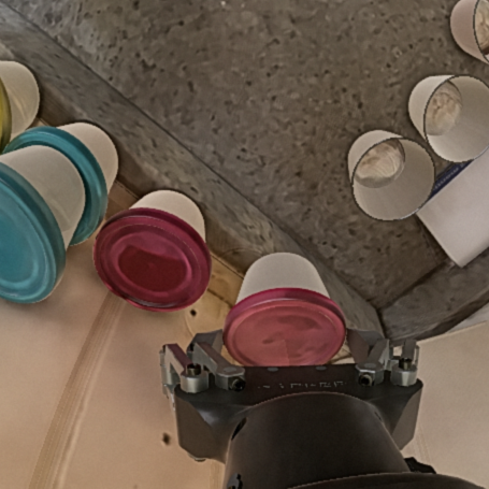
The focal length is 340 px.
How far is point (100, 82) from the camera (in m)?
0.257
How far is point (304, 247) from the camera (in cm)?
36.2
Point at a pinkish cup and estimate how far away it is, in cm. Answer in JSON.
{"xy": [480, 28], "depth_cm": 21.8}
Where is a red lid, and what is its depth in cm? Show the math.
Pixel: (283, 341)
Opposite edges: (222, 327), (345, 327)
Apparent span = 345 - 222 = 123 px
Real span ~ 7.7 cm
Depth = focal length * real span / apparent span = 340 * 7.7 / 123 = 21.3 cm
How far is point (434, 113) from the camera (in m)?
0.267
